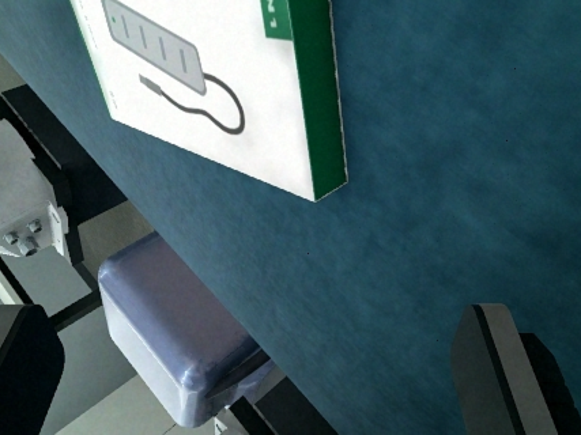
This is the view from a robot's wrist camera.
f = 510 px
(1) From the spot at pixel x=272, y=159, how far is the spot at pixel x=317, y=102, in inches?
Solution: That's roughly 1.5 inches.
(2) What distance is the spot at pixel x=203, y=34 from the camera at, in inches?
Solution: Looks like 8.8 inches.
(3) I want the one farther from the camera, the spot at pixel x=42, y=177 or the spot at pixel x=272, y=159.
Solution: Looks like the spot at pixel x=42, y=177.
